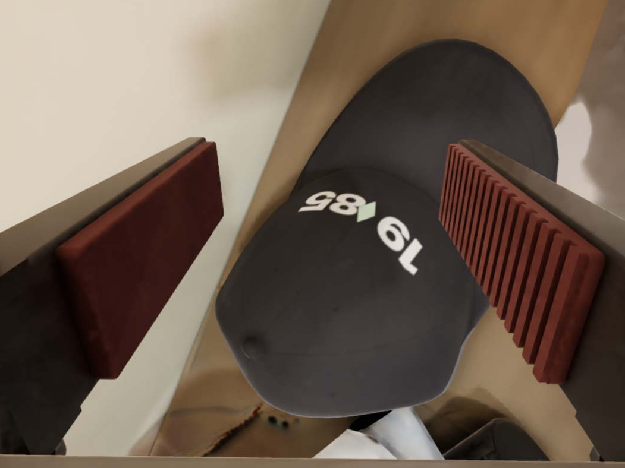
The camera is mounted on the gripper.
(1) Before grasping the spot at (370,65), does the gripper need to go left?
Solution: no
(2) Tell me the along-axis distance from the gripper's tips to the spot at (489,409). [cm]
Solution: 6.3
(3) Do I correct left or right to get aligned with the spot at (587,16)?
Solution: right
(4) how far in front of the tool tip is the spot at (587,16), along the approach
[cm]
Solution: 15.0
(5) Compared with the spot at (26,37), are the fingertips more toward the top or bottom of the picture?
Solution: bottom
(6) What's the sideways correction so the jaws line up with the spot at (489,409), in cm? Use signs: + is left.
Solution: -9.2
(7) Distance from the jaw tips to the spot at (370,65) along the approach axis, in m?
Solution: 0.183
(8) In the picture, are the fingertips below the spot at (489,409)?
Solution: no
